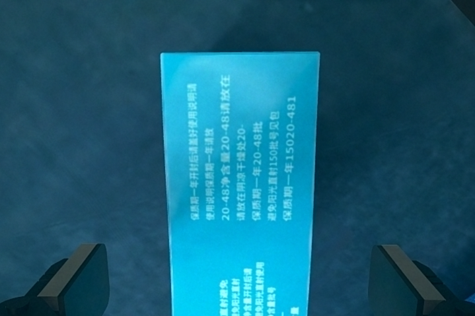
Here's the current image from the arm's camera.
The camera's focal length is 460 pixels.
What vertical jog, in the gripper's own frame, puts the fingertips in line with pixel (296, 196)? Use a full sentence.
In the gripper's frame, the vertical correction needed to align with pixel (296, 196) is 0.8 in up.
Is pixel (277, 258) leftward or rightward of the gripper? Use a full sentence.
Pixel (277, 258) lies to the gripper's right.
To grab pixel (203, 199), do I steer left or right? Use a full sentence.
With respect to the fingers, pixel (203, 199) is located on the left.
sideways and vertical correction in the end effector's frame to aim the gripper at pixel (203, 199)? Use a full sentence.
The sideways and vertical offset from the gripper's axis to pixel (203, 199) is 0.5 in left and 0.8 in up.
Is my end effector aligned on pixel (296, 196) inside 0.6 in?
No.
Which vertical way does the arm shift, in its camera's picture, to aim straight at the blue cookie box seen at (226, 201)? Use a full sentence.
In image space, the end effector points at the blue cookie box after moving up.
